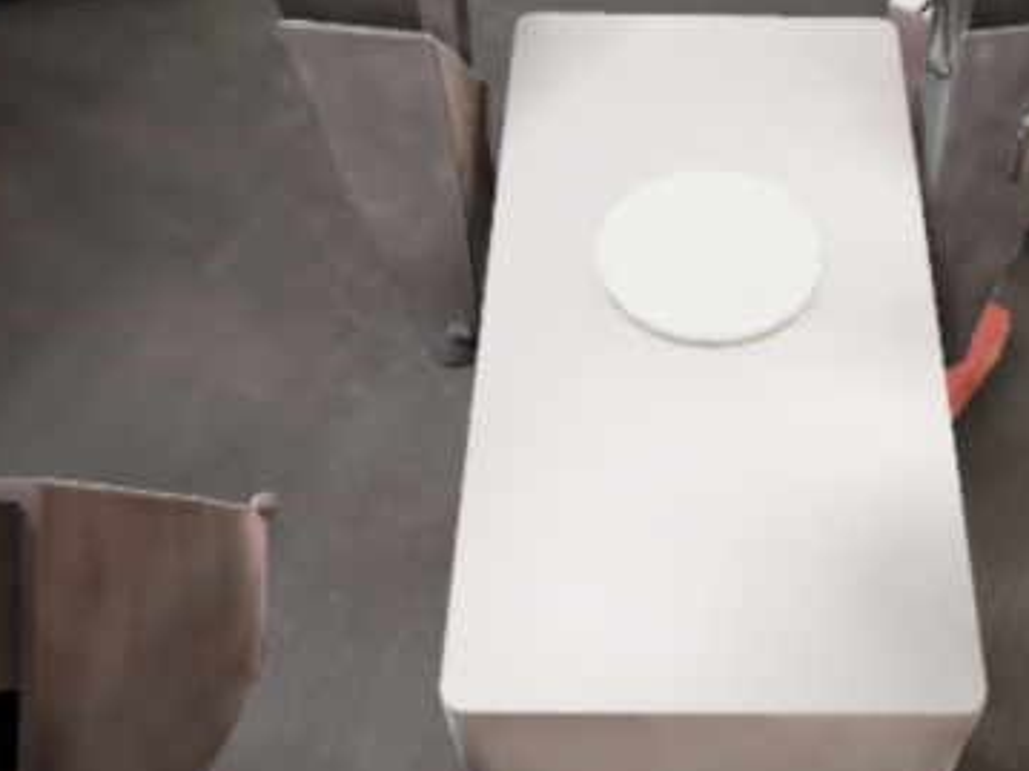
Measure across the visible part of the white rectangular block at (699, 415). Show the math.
Physical size ≈ 3.5 cm
Opposite edges: (470, 415), (948, 415)
Apparent size = 948 - 470 = 478 px
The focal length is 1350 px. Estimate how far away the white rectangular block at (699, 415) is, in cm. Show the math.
Distance from the camera = focal length * physical size / apparent size = 1350 * 3.5 / 478 = 9.9 cm
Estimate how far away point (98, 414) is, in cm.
23.1
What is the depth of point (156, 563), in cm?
7.5
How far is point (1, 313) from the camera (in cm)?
24.4
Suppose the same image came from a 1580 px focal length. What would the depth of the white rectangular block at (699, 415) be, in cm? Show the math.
Distance from the camera = focal length * physical size / apparent size = 1580 * 3.5 / 478 = 11.6 cm
